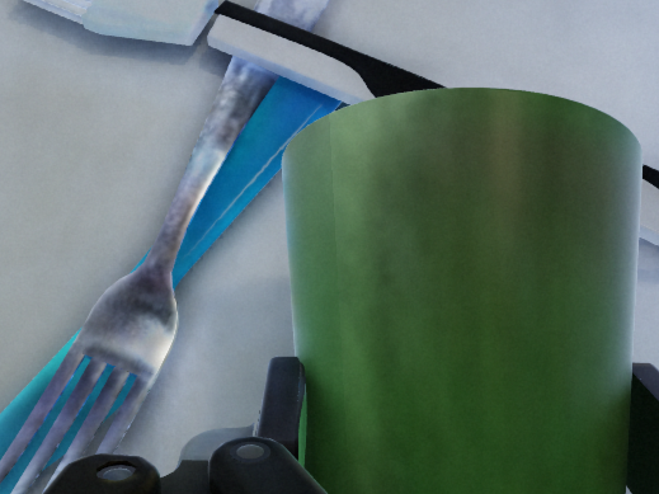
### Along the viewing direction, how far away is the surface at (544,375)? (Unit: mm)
133

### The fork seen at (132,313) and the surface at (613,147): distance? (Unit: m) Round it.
0.13

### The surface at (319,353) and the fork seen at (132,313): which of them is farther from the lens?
fork seen at (132,313)

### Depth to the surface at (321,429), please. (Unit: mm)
145

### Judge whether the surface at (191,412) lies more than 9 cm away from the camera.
yes

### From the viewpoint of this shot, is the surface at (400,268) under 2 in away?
no

